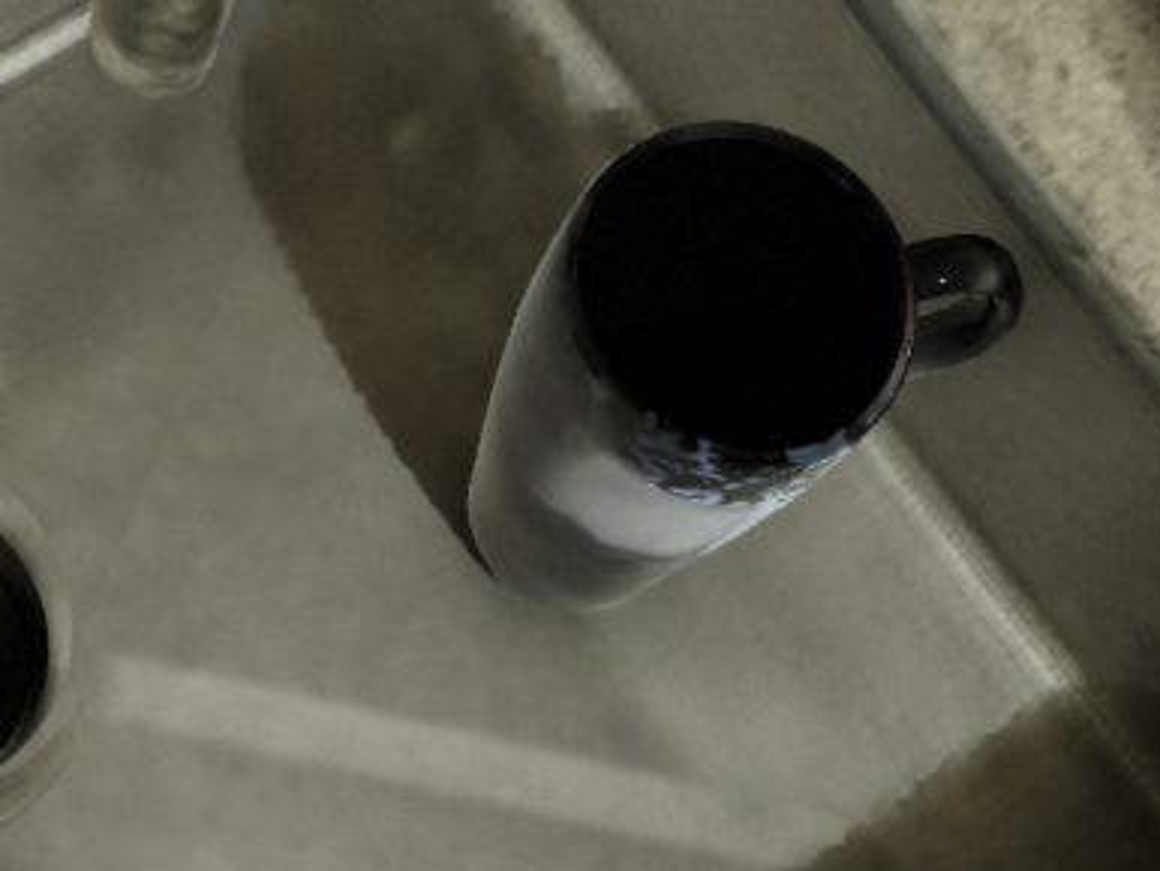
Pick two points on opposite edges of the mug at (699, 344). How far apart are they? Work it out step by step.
True span: about 8.9 cm
Edges: (584, 189), (806, 486)
Span in the image = sqrt((806 - 584)^2 + (486 - 189)^2) = 371 px
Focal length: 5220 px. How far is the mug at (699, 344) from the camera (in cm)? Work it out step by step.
Distance = focal length * true span / span in the image = 5220 * 8.9 / 371 = 125.2 cm
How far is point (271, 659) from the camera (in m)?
1.36
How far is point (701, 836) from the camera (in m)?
1.38
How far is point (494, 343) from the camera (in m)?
1.41
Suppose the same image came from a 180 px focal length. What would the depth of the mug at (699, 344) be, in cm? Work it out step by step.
Distance = focal length * true span / span in the image = 180 * 8.9 / 371 = 4.3 cm
